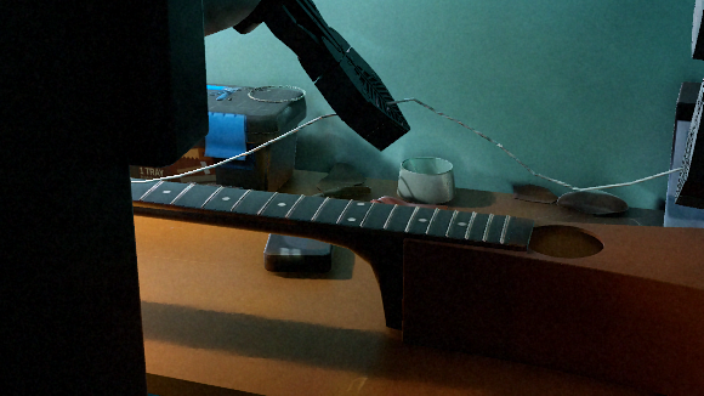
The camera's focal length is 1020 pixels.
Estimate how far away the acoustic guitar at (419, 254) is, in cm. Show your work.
Actual size ≈ 10.7 cm
Edges: (412, 344), (424, 207)
Size in the image = sqrt((424 - 412)^2 + (344 - 207)^2) = 138 px
Depth = focal length * actual size / size in the image = 1020 * 10.7 / 138 = 79.1 cm
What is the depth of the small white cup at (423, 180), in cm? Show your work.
Actual size ≈ 6.0 cm
Edges: (398, 180), (455, 180)
Size in the image = 455 - 398 = 57 px
Depth = focal length * actual size / size in the image = 1020 * 6.0 / 57 = 107.4 cm
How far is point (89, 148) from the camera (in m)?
0.439
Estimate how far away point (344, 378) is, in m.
0.761
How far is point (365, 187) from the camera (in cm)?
109.7
